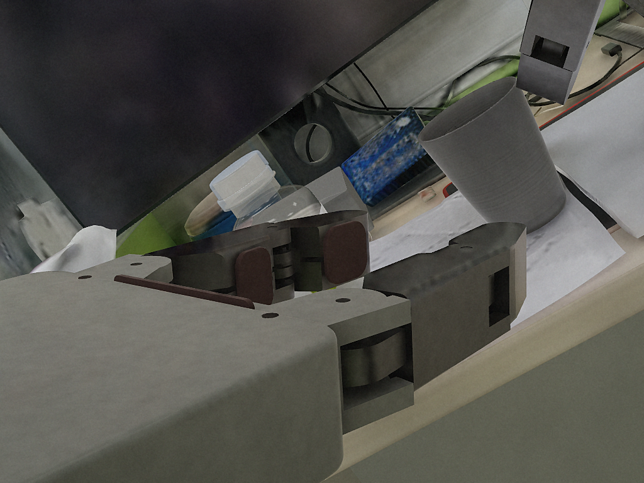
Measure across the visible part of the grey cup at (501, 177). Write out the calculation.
True size ≈ 12.3 cm
Endpoints: (461, 98), (529, 233)
Size in pixels = √((529 - 461)² + (233 - 98)²) = 151 px
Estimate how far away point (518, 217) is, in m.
0.568
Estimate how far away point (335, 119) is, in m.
0.962
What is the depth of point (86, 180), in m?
0.825
